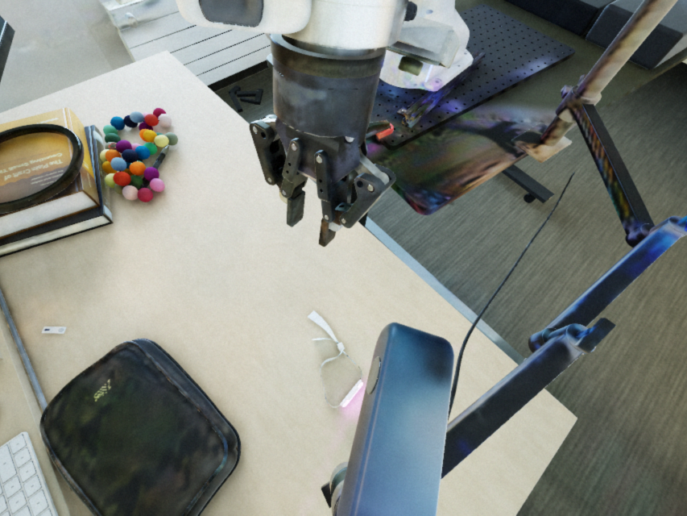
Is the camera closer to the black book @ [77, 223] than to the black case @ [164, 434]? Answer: no
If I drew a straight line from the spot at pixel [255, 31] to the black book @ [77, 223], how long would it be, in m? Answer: ~0.558 m
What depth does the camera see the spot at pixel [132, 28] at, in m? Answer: ~1.324 m
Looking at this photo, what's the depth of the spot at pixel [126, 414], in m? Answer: ~0.366 m
